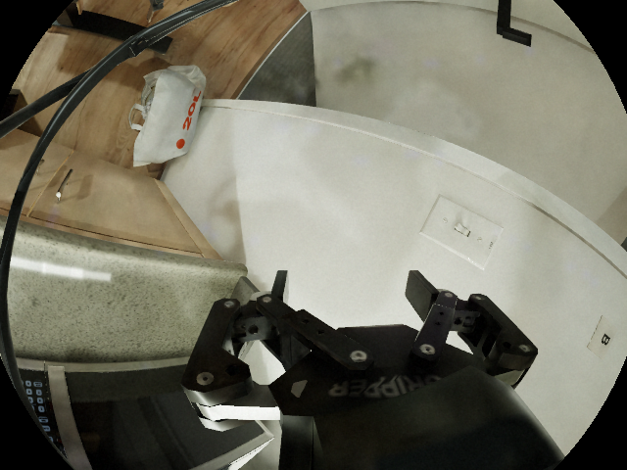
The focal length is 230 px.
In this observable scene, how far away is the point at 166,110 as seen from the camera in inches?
23.58

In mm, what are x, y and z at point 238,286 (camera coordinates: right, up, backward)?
(-162, -111, -475)

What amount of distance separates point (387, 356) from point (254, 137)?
2.042 feet

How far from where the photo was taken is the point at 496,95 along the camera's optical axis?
642 millimetres

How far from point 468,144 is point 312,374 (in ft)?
3.920

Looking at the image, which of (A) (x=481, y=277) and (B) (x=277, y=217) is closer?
(A) (x=481, y=277)

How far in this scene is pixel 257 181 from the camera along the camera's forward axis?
1.747 ft

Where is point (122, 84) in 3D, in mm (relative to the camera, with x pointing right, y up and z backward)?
(-802, 633, -589)

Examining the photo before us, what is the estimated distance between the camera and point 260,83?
42.27 inches

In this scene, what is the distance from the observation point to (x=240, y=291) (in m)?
0.469

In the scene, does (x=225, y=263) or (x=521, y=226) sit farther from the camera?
(x=225, y=263)

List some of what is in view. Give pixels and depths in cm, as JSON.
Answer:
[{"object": "white plastic bag", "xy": [161, 126], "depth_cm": 63.7}, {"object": "wall light switch", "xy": [437, 229], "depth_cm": 30.6}]

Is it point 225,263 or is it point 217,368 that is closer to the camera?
point 217,368

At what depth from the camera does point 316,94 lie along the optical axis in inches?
53.89

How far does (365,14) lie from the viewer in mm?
795

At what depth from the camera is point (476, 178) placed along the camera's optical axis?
0.944 ft

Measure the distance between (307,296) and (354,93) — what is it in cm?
124.6

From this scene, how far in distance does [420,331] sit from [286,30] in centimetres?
152.3
